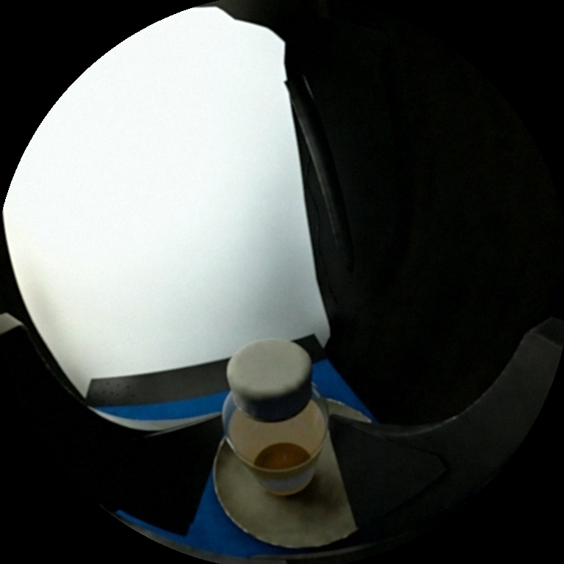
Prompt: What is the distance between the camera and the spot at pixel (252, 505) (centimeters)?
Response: 11.4

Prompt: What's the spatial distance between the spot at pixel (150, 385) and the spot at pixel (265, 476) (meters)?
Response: 0.289

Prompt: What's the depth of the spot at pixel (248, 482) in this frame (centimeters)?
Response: 14.3

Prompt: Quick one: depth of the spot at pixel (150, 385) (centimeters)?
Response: 26.2

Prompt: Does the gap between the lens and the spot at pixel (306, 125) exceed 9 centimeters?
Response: yes

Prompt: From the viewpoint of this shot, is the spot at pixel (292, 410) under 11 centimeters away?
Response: yes

